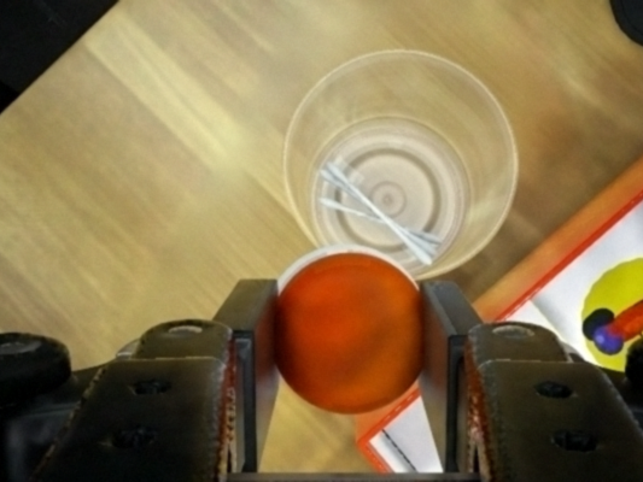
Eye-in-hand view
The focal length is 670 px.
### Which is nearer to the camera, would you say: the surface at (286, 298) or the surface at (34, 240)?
surface at (286, 298)

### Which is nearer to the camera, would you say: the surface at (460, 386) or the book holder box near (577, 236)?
surface at (460, 386)

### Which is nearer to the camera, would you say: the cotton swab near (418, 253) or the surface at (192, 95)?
cotton swab near (418, 253)

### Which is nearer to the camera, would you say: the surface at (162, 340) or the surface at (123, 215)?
surface at (162, 340)

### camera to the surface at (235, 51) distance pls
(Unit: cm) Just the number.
35.8

